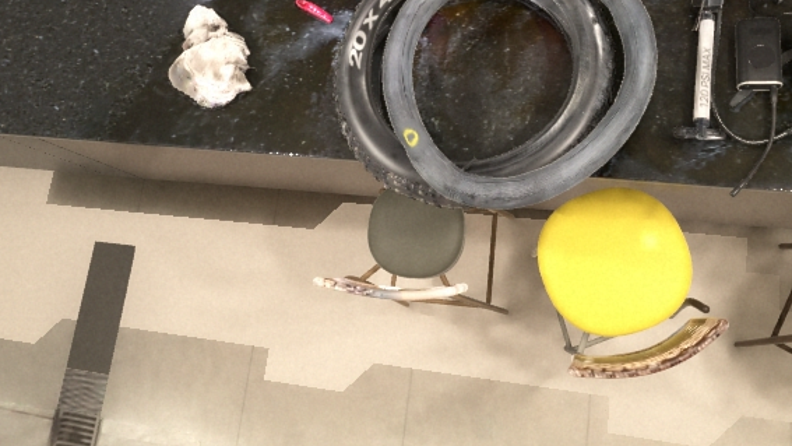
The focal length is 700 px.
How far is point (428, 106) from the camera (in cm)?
149.7
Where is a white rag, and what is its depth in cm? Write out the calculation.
Pixel: (221, 59)
Endpoints: (201, 105), (227, 28)
Span in the image = √((227 − 201)² + (105 − 28)²) = 81 px
True span ≈ 18.8 cm
Distance = focal length × true span / span in the image = 700 × 18.8 / 81 = 162.5 cm
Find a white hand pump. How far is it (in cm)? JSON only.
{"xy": [704, 66], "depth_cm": 135.2}
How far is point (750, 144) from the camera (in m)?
1.332
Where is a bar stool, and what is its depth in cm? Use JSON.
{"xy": [433, 248], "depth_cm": 171.9}
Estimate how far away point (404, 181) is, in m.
1.365
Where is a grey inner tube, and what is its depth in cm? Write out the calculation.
Pixel: (446, 174)
Endpoints: (397, 136), (642, 3)
Span in the image = √((642 − 397)² + (136 − 3)²) = 279 px
True span ≈ 52.1 cm
Distance = focal length × true span / span in the image = 700 × 52.1 / 279 = 130.7 cm
